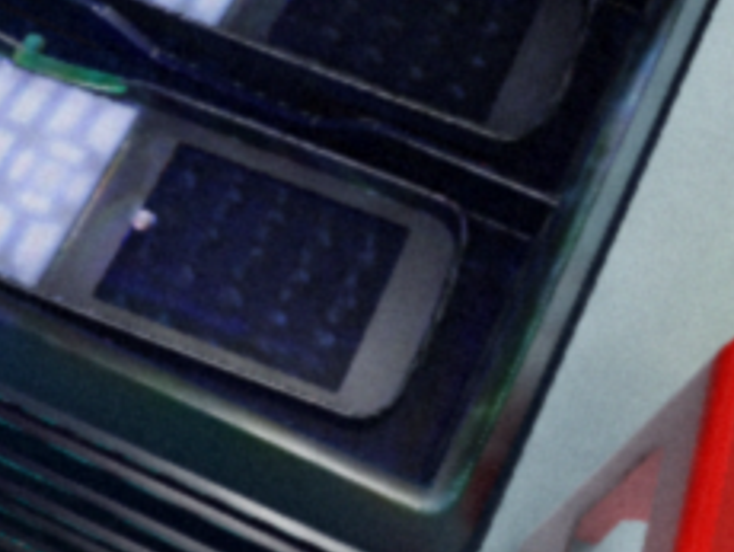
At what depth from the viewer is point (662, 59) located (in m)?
0.33

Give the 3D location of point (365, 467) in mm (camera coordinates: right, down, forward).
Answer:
(0, 32, 275)

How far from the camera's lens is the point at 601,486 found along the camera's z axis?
1059mm

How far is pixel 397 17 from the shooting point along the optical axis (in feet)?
1.12

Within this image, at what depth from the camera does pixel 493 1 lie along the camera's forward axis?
1.134ft

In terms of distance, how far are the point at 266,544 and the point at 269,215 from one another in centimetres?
6.2

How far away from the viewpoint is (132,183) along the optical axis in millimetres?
312

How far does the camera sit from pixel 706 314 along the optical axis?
1.41 metres

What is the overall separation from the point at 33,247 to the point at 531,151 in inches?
3.98

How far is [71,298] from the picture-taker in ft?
0.98

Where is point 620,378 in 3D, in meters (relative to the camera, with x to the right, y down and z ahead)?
(0.215, 0.086, 1.368)

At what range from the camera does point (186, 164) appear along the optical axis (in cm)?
31.8

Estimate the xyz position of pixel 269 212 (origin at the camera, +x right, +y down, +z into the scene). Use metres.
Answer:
(-0.019, -0.013, 0.314)

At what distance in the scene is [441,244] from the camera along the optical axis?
31.1 centimetres
